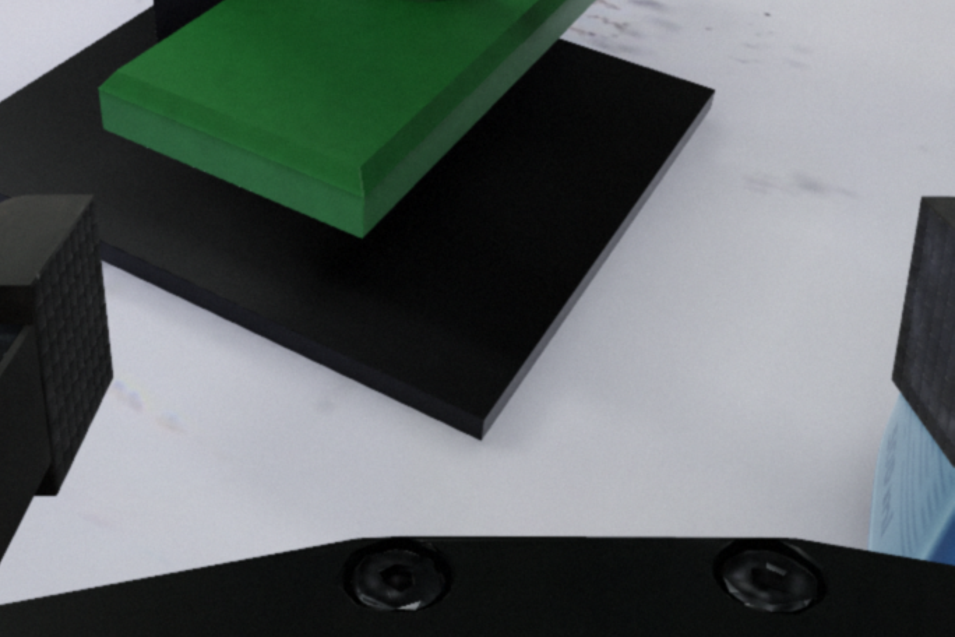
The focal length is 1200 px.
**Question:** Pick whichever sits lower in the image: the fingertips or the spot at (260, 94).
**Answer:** the fingertips

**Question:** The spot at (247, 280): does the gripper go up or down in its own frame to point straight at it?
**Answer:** down

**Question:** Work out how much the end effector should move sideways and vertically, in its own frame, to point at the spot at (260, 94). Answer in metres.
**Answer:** left by 0.040 m; down by 0.025 m

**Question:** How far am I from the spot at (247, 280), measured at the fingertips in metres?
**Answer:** 0.182 m

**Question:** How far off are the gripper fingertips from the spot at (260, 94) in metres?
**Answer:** 0.151 m

